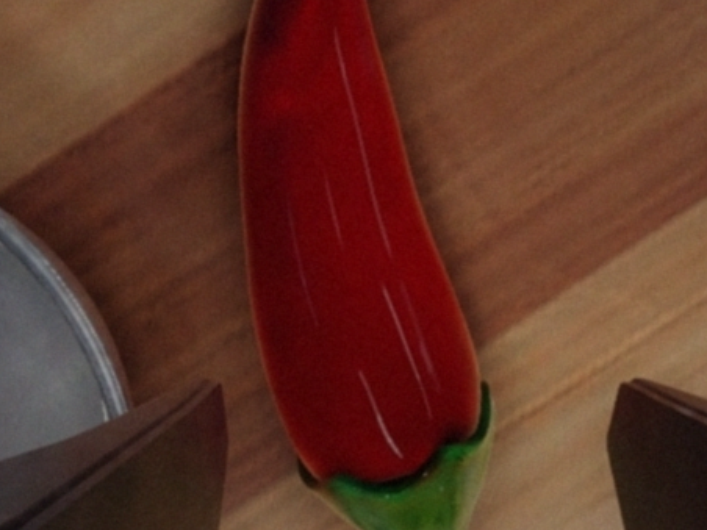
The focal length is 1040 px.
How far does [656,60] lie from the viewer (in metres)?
0.154

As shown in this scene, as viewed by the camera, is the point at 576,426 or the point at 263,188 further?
the point at 576,426

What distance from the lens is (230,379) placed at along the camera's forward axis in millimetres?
159

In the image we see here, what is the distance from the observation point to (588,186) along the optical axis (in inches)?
6.14

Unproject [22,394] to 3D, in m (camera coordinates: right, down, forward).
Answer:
(-0.049, 0.019, 0.157)

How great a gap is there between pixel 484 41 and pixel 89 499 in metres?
0.105

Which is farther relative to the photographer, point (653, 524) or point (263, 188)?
point (263, 188)

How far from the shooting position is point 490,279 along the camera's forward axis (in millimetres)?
157

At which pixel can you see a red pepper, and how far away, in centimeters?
[365, 311], 13.0 centimeters

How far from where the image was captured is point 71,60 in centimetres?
15.3

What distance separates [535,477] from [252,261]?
5.7 cm

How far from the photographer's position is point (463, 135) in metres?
0.155

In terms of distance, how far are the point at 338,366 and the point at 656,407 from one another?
0.042 metres

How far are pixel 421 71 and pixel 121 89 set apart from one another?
0.045 metres

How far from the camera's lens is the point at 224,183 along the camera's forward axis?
0.510ft

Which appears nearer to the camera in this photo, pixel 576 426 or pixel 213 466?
pixel 213 466

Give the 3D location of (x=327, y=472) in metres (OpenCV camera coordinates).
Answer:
(-0.003, 0.027, 0.138)

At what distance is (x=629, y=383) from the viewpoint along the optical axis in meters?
0.115
